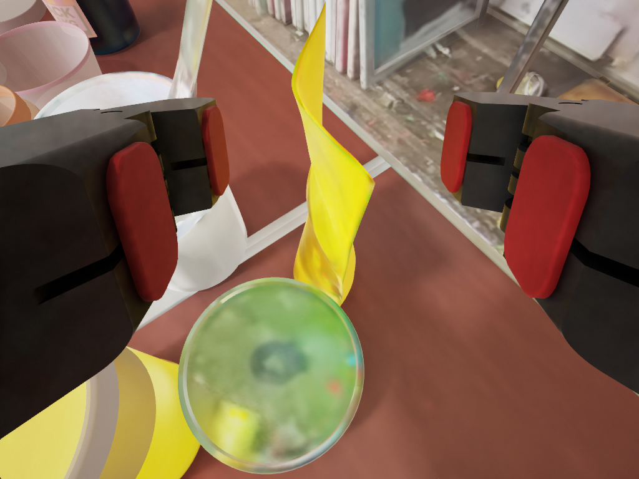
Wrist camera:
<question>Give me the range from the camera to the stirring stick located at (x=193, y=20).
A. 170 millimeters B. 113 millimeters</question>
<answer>A</answer>
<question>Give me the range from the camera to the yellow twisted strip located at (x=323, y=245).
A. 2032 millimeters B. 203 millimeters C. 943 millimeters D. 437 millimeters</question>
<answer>B</answer>
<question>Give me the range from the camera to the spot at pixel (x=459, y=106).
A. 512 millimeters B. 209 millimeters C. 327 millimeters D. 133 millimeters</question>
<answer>D</answer>
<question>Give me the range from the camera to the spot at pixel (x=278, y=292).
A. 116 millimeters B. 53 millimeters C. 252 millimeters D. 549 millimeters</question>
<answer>C</answer>
